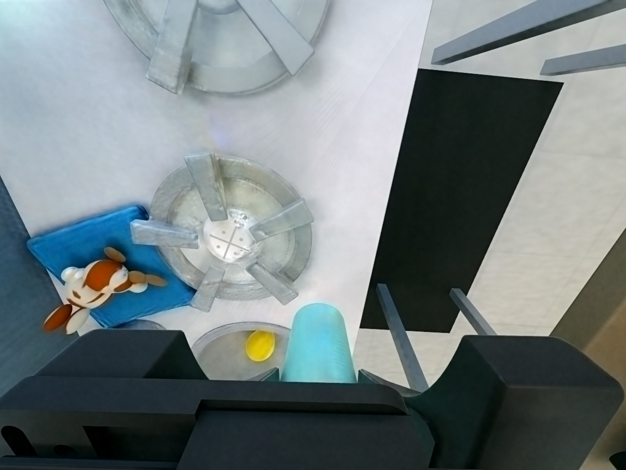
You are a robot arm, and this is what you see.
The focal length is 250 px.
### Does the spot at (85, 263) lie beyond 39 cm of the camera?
No.

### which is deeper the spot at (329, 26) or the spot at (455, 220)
The spot at (455, 220).

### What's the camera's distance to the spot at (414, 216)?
74.6 cm.

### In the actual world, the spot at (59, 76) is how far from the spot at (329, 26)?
17.5 cm.

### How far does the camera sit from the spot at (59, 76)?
16.2 cm.

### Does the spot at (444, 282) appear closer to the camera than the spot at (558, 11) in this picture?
No.

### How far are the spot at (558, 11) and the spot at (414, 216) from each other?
50.7 cm.

